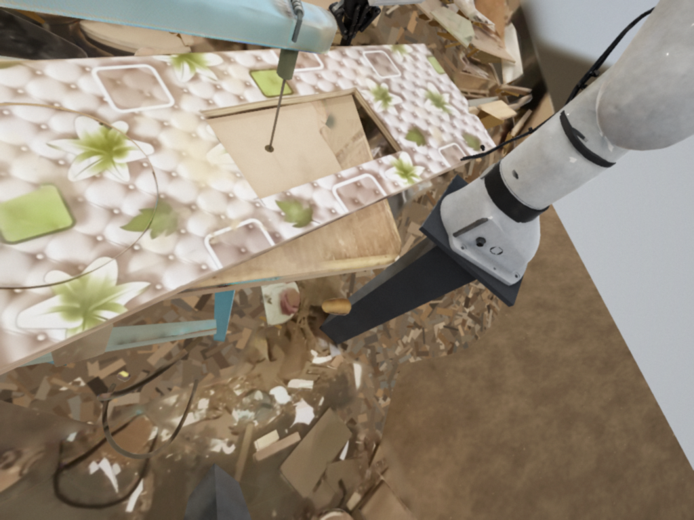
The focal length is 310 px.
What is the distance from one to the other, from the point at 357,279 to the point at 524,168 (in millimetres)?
1145

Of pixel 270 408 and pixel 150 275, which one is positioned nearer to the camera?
pixel 150 275

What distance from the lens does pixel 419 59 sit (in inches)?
32.23

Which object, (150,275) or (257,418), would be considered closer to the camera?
(150,275)

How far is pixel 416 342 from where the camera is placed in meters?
1.640

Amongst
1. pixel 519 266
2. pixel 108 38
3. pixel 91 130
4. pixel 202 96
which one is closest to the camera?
pixel 91 130

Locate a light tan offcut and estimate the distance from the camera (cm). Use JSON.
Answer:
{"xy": [502, 110], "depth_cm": 131.4}

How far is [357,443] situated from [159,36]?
1.633 metres

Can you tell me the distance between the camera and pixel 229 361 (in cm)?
122.0

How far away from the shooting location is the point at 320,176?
0.554m

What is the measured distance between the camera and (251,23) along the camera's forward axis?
0.322 m

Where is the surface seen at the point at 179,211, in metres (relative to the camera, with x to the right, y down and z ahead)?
(-0.226, -0.065, 0.414)

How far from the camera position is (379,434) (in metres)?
1.391

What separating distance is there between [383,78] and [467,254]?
1.515 feet

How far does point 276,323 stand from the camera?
4.106 feet

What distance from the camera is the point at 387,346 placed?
1.566 metres

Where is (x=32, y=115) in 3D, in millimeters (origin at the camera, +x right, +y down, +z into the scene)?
(-407, -187, 397)

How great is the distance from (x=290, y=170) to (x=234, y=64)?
0.754ft

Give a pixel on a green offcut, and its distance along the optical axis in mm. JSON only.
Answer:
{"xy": [458, 32], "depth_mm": 1318}
